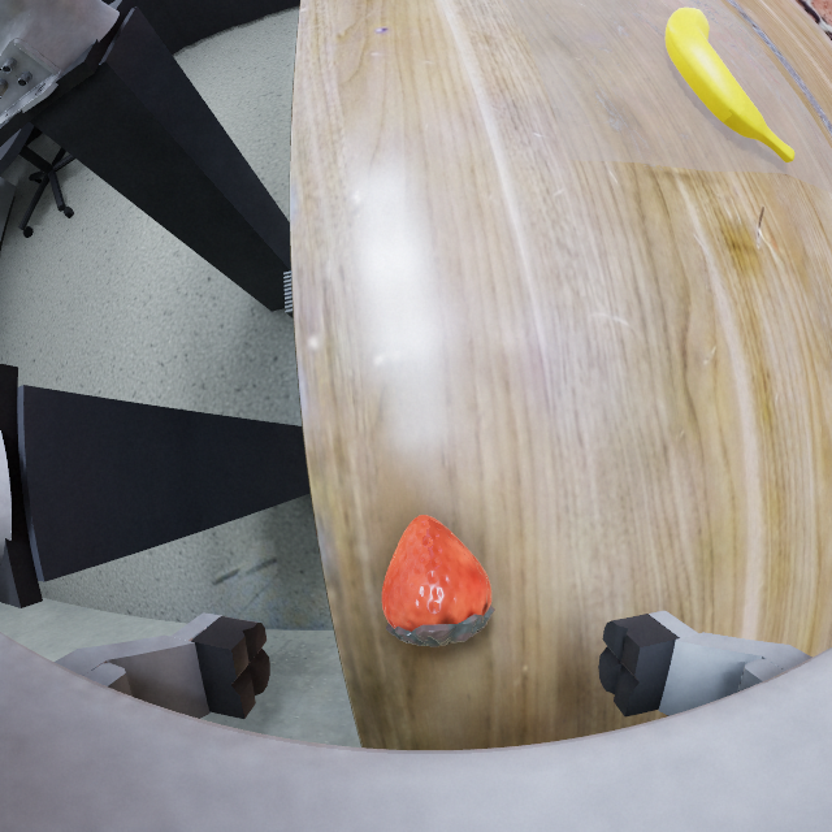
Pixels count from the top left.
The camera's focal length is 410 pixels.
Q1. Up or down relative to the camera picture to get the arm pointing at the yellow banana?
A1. up

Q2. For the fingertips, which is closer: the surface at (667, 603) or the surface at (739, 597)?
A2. surface at (667, 603)

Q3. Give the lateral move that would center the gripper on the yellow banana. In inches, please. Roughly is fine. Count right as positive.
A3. 7

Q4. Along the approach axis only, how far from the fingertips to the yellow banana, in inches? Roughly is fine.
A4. 2

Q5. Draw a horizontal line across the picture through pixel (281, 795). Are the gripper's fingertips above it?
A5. yes

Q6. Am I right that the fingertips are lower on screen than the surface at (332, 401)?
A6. yes

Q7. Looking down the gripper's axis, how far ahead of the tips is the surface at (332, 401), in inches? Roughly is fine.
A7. 4

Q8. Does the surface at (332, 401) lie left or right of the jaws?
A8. left

